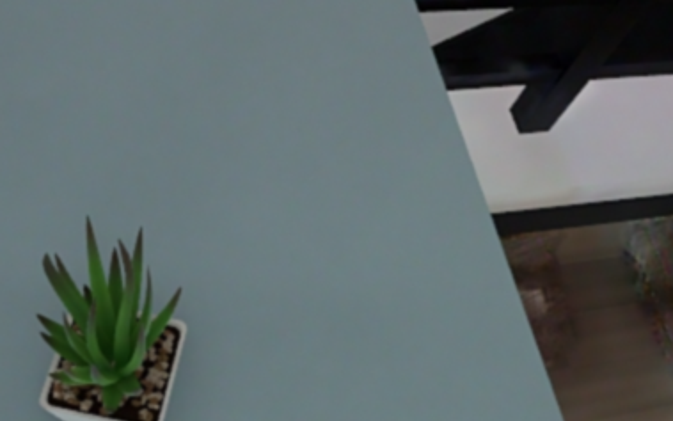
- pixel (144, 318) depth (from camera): 0.295 metres
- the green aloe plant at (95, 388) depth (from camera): 0.329 metres
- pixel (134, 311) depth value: 0.320 metres
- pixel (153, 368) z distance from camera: 0.338 metres
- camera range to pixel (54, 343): 0.305 metres
